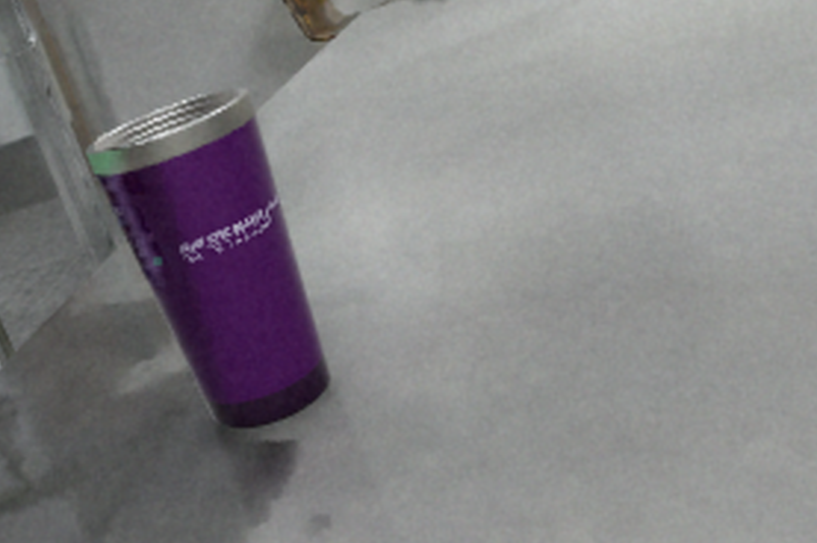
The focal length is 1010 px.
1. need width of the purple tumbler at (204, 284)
0.071 metres
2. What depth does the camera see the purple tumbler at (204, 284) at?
0.473 metres
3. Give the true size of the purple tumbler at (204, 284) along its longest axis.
0.172 metres
